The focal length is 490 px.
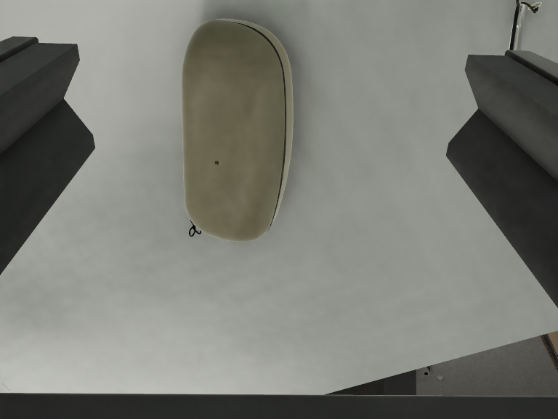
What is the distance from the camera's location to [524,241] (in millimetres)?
72

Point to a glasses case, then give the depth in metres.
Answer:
[242, 133], 0.319 metres

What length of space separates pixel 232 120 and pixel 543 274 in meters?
0.265

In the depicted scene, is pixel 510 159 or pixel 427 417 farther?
pixel 510 159

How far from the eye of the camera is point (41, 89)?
7.7 centimetres

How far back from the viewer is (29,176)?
7.8 centimetres

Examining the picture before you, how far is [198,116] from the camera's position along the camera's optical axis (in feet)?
1.053

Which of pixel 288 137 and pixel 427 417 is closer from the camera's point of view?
pixel 427 417

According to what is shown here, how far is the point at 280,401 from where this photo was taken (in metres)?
0.024

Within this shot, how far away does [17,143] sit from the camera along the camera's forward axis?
0.079m

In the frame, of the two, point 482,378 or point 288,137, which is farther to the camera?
point 482,378

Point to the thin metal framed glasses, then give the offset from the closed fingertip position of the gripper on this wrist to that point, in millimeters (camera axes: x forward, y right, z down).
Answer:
(519, 33), offset (197, 150, -82)

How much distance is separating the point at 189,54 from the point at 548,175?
0.281m

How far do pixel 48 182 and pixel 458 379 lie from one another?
95.7 cm

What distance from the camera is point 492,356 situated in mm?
863

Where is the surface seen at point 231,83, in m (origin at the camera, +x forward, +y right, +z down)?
(0.309, -0.030, -0.079)

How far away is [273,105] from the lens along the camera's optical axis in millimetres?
317

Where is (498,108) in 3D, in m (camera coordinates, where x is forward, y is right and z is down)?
(0.085, 0.038, -0.017)

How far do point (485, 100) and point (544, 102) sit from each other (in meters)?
0.021
